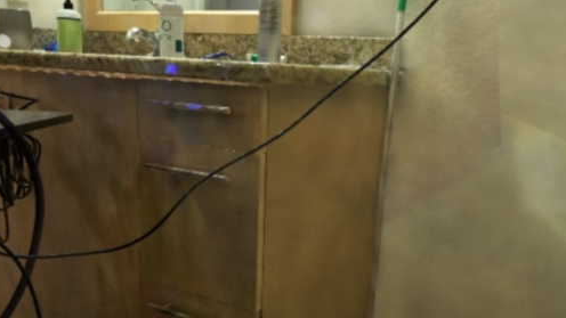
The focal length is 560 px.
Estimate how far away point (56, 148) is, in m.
1.252
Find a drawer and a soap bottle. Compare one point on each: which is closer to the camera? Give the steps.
Drawer: pixel (204, 116), depth ~ 103.2 cm
Soap bottle: pixel (66, 33), depth ~ 164.9 cm
Compare the depths: 103.2 < 164.9
Closer: drawer
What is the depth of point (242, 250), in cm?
103.5
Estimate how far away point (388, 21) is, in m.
1.403
